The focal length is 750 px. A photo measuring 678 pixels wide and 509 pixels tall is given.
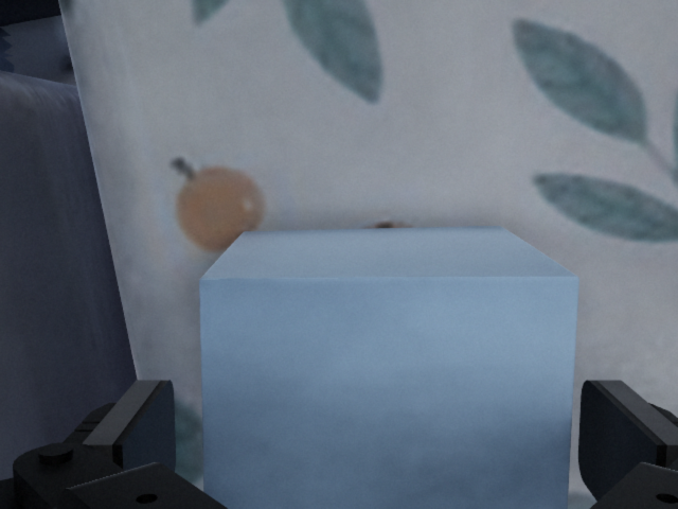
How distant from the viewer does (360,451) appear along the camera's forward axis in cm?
14.4

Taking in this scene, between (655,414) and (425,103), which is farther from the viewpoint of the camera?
(425,103)

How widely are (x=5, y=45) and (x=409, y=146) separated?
53.7cm

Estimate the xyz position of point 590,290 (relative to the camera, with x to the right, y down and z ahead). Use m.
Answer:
(0.070, 0.010, 0.210)

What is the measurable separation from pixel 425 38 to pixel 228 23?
0.05 m

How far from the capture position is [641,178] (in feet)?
0.67

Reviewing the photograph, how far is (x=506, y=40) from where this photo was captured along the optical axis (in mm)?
199

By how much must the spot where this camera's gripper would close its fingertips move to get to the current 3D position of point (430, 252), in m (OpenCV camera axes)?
(0.012, -0.035, 0.000)

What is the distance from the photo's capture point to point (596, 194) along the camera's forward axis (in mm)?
206

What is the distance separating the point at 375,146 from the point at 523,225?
0.05m

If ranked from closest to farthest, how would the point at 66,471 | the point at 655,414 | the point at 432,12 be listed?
the point at 66,471, the point at 655,414, the point at 432,12

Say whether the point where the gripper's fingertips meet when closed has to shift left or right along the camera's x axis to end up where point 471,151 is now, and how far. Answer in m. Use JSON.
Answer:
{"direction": "right", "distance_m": 0.028}

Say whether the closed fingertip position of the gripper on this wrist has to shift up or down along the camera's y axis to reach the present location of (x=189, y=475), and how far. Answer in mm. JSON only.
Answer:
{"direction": "down", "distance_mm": 29}

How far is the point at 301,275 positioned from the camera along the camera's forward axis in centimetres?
14.2

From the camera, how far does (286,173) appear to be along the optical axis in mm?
203

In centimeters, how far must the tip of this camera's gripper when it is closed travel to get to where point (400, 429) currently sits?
2.1

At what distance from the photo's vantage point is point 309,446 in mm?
144

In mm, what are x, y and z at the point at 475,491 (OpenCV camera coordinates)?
(26, 46, 145)

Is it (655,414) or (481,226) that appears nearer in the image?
(655,414)

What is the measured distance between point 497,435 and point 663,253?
95 millimetres

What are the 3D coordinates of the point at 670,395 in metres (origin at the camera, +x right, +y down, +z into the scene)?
(0.094, 0.040, 0.214)

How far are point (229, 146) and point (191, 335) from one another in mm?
54

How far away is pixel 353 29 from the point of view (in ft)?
0.65

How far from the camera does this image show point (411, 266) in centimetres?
14.9

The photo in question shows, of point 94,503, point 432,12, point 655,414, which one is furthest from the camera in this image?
point 432,12
